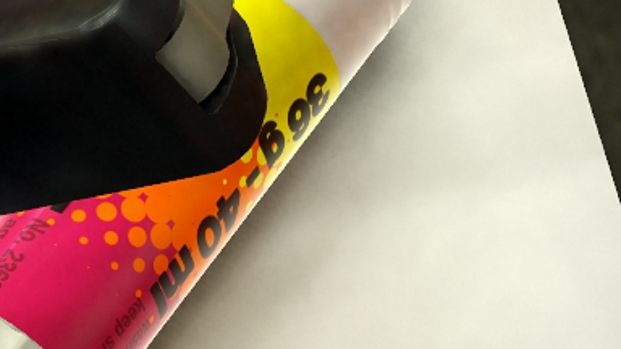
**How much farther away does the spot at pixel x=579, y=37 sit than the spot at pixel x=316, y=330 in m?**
0.785 metres.

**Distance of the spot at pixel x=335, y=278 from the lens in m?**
0.523 metres.

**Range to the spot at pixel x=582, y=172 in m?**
0.537 metres.

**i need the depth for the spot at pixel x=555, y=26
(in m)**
0.550 metres.

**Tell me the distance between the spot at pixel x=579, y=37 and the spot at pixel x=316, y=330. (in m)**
0.795 metres.

